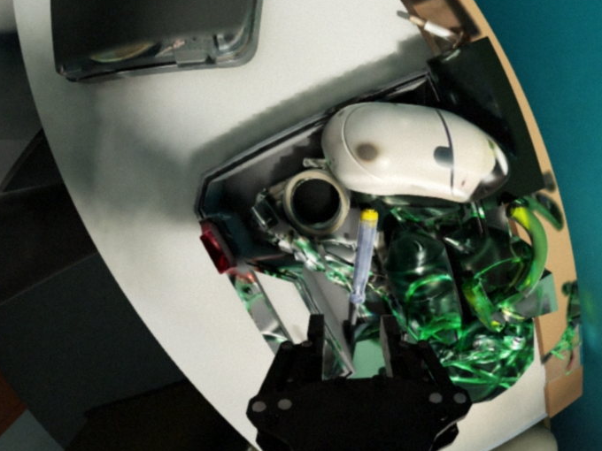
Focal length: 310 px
[request] What is the up/down distance the TCP must travel in the tool frame to align with the small white cylinder located at column 425, row 24? Use a full sentence.
[reply] Viewed through the wrist-mounted camera, the small white cylinder located at column 425, row 24 is displaced vertically from the gripper's boresight by 195 millimetres up.
[request] Relative to my gripper, is the beige ring located at column 307, row 231 on the left or the right? Use a full sentence.
[reply] From the hand's current position, the beige ring located at column 307, row 231 is to the left.
[request] In the left-right direction, how far is the slim screwdriver located at column 356, row 293 from the fingers? Use a full sentence.
[reply] For the fingers to line up with the slim screwdriver located at column 356, row 293, the hand should shift 9 millimetres right.
[request] How far is point column 546, row 7 from the end of the gripper fingers? Use a full sentence.
[reply] Right now, point column 546, row 7 is 289 millimetres from the gripper tips.
[request] Does the hand's line of travel pass point column 391, row 231 at a distance of 27 millimetres or less? Reply YES or NO.
[reply] NO
[request] what sideways move puts the gripper in line with the small white cylinder located at column 425, row 24? Use a full sentence.
[reply] The left/right gap between the gripper fingers and the small white cylinder located at column 425, row 24 measures 62 millimetres right.
[request] how far forward along the tool axis is the slim screwdriver located at column 356, row 293 relative to the finger tips
Use a full sentence.
[reply] Moving straight along its axis, the tool tip reaches the level of the slim screwdriver located at column 356, row 293 after 78 millimetres.
